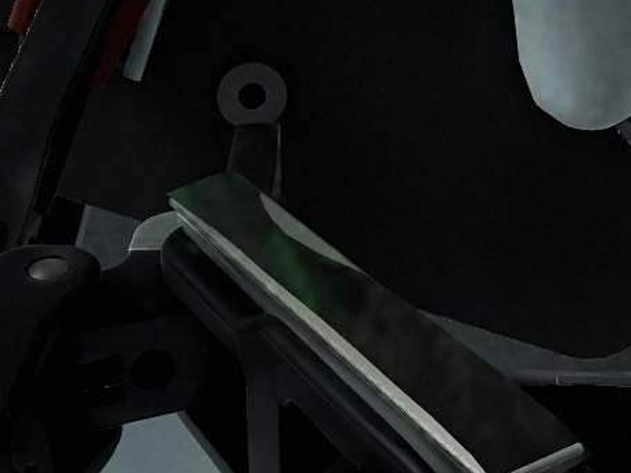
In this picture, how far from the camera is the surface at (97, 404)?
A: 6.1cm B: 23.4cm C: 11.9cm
C: 11.9cm
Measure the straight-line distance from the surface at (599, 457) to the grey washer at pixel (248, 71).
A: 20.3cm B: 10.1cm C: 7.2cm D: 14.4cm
A: 20.3cm
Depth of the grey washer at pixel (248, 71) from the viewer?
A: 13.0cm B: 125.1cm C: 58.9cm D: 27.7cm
D: 27.7cm
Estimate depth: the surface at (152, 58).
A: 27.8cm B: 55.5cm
A: 27.8cm
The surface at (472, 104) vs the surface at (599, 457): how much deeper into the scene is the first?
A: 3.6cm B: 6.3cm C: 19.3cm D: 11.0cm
C: 19.3cm
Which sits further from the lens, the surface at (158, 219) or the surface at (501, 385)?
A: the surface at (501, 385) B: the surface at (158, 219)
B: the surface at (158, 219)
